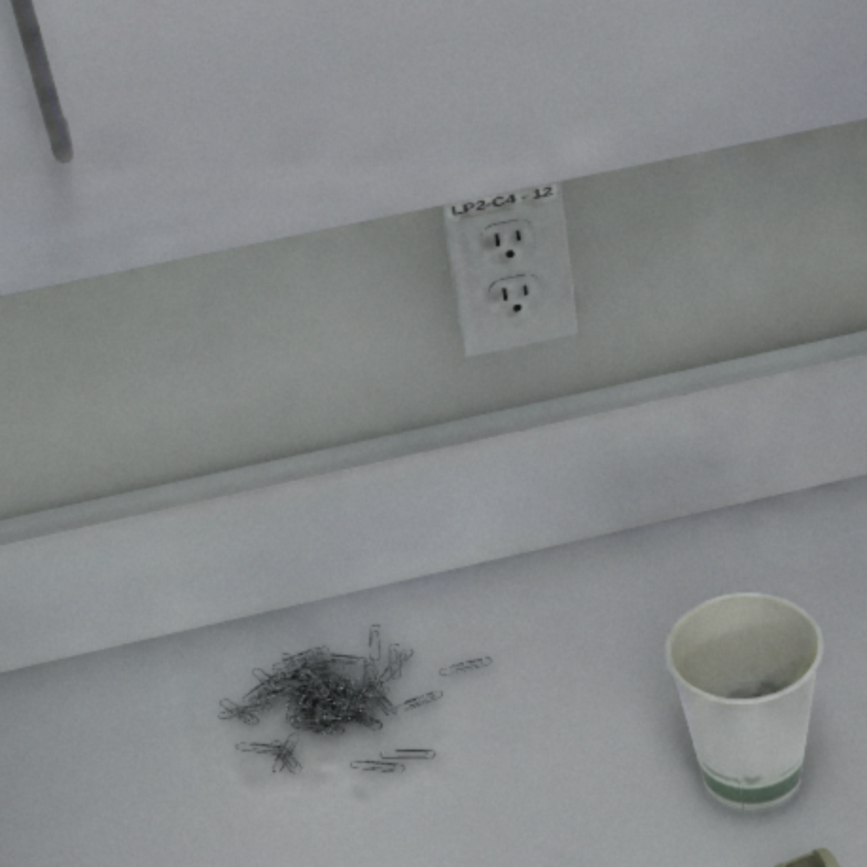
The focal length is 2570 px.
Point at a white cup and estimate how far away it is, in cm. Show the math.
Pixel: (750, 638)
Opposite edges: (716, 802), (753, 592)
Size in pixels = sqrt((753 - 716)^2 + (802 - 592)^2) = 213 px
Physical size ≈ 12.5 cm
Depth = focal length * physical size / size in pixels = 2570 * 12.5 / 213 = 150.8 cm
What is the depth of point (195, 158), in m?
1.089
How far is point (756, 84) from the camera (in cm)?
114.3
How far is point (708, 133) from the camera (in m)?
1.153
